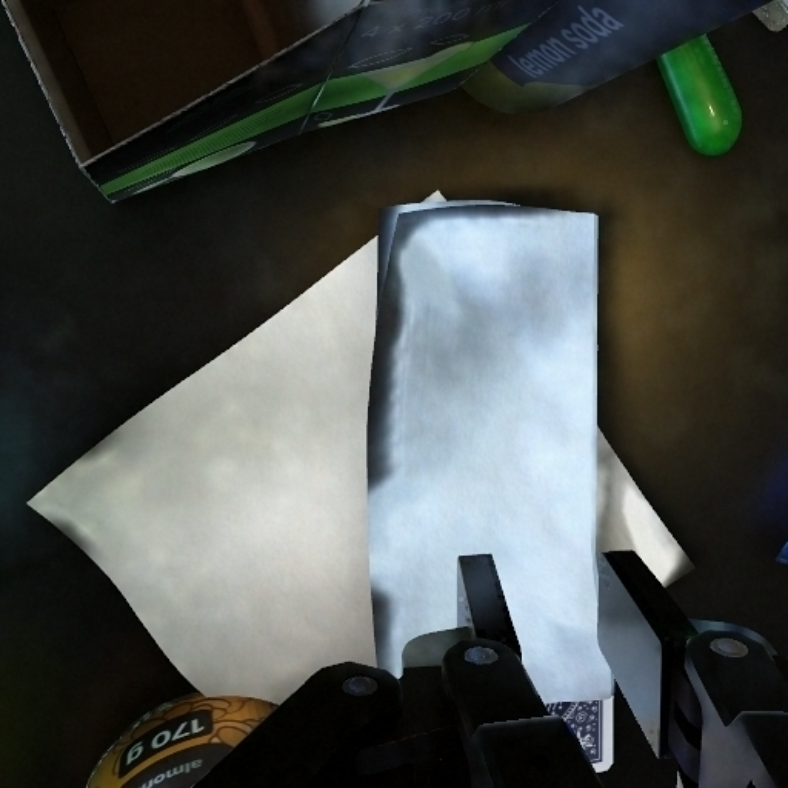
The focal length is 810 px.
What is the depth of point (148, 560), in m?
0.253
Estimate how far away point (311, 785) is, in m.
0.097
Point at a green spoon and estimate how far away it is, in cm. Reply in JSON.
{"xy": [707, 103], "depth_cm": 27.8}
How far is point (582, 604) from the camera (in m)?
0.278
